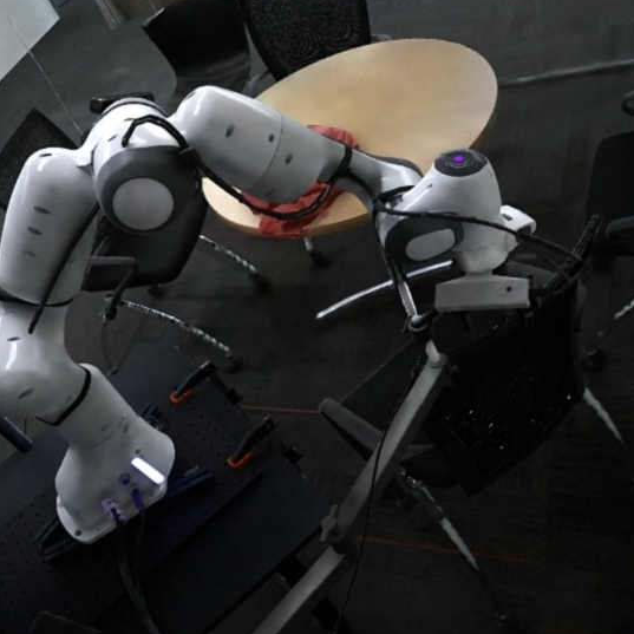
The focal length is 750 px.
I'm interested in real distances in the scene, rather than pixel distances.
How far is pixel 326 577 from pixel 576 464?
143.1cm

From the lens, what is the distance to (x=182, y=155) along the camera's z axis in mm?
842

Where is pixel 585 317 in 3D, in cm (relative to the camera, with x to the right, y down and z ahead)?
(84.8, 0.0, 239.3)

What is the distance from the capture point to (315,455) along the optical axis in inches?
93.80

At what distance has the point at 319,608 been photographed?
68.77 inches

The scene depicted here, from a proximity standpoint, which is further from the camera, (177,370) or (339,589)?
(339,589)

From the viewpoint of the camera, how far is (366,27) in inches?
108.87

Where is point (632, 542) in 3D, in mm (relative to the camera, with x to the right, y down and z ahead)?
(779, 558, 1865)

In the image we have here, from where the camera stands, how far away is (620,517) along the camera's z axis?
6.289 feet

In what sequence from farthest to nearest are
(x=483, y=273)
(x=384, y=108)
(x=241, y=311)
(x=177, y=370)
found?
(x=241, y=311) → (x=384, y=108) → (x=177, y=370) → (x=483, y=273)

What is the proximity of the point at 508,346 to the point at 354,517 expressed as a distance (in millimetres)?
689

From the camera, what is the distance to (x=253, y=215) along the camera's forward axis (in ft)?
6.859

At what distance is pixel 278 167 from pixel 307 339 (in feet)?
6.116

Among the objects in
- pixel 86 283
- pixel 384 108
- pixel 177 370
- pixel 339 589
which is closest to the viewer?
pixel 177 370

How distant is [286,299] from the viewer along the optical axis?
2958mm

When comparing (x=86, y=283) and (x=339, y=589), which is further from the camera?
(x=86, y=283)

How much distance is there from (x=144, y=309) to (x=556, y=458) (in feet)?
4.771

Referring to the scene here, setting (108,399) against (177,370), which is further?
(177,370)

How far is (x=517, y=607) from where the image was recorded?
1850 millimetres

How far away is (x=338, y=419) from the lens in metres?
1.643

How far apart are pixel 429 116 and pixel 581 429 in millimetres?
980

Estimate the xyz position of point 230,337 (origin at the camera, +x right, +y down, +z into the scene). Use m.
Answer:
(-0.337, 0.078, 2.917)

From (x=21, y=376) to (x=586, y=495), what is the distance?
1.555 m
